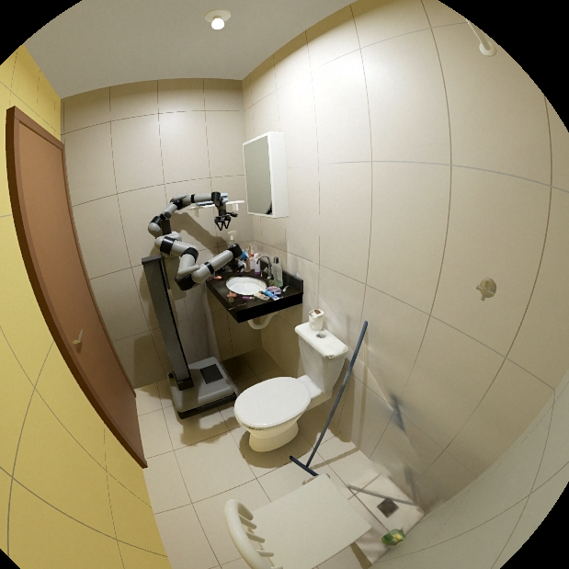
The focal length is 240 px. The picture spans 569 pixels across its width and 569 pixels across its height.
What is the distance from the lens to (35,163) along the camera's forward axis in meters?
0.590

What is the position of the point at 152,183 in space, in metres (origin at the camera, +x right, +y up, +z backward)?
(-0.914, 0.744, -1.460)

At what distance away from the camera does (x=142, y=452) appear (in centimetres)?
121.9

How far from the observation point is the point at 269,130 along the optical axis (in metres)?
1.433

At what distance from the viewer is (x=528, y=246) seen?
468 millimetres

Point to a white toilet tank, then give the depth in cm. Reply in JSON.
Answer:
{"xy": [325, 347], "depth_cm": 125.8}

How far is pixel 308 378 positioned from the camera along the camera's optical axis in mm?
1533

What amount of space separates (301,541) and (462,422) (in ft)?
2.656

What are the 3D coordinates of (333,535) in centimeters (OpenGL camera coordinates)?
(23.0, -96.3, -57.7)

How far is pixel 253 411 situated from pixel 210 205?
55.14 inches

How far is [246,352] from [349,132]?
2125 millimetres

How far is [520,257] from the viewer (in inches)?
19.57

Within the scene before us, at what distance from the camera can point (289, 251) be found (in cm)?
163.3

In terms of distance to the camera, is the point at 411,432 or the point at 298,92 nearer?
the point at 411,432

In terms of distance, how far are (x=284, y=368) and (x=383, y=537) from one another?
5.329 feet

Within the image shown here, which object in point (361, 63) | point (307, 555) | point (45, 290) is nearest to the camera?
point (307, 555)

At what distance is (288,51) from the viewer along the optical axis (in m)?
1.010

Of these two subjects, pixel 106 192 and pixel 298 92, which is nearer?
pixel 298 92
